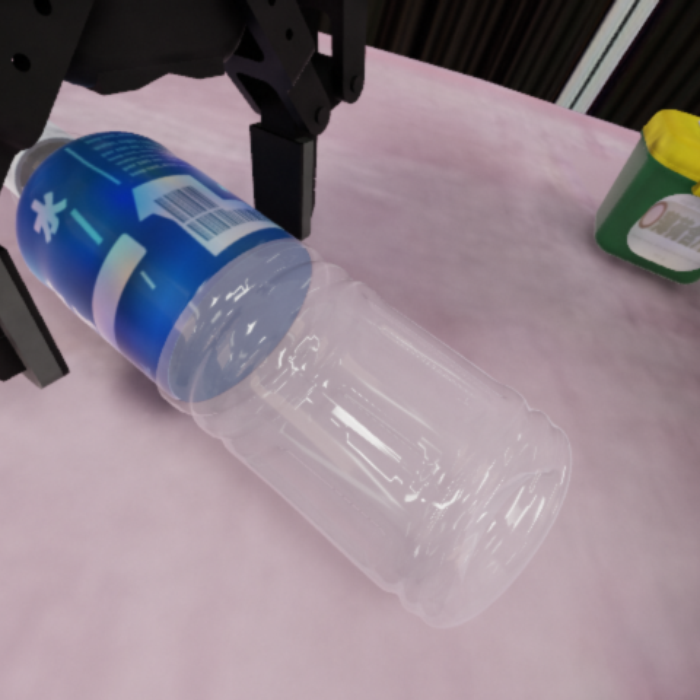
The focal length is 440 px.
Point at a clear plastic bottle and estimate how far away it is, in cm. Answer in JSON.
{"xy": [337, 374], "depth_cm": 10.5}
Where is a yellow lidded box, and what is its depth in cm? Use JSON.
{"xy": [649, 228], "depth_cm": 26.9}
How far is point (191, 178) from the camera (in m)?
0.129
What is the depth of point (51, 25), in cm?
6.8
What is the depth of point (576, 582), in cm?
15.0
